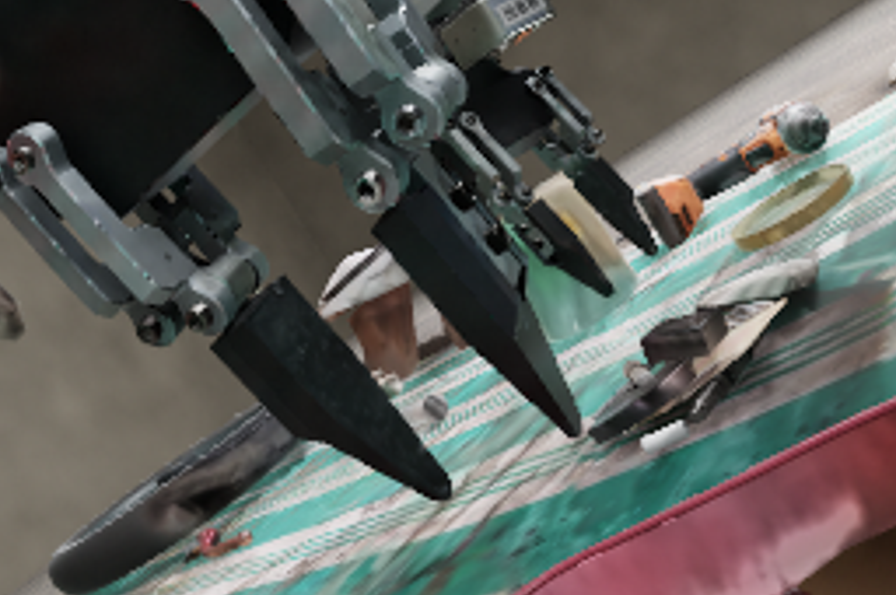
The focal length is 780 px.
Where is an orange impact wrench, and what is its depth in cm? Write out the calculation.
Pixel: (810, 134)
Endpoints: (651, 221), (825, 112)
Apparent size = sqrt((825 - 651)^2 + (221 - 112)^2) = 205 px
True size ≈ 20.6 cm
Distance from the camera = focal length * true size / apparent size = 780 * 20.6 / 205 = 78.4 cm
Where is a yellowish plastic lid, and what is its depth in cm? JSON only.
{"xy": [754, 225], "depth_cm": 63.9}
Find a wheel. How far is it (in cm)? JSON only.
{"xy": [211, 470], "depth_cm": 90.4}
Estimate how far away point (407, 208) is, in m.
0.128
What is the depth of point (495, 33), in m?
0.348
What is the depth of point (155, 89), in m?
0.122
